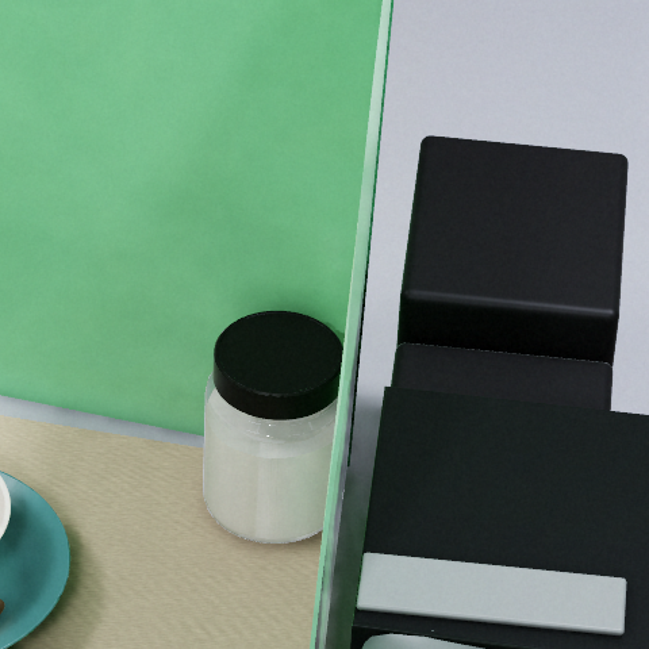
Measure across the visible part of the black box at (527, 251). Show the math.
Physical size ≈ 16.5 cm
Edge pixels: (407, 240), (623, 260)
Size in the image = √((623 − 407)² + (260 − 240)²) = 217 px
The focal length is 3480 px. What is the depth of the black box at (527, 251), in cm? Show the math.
Depth = focal length × physical size / size in the image = 3480 × 16.5 / 217 = 264.6 cm
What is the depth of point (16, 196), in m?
2.850
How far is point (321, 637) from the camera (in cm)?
259.1
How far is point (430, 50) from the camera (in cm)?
340.9
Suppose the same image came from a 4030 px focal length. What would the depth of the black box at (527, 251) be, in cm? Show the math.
Depth = focal length × physical size / size in the image = 4030 × 16.5 / 217 = 306.4 cm
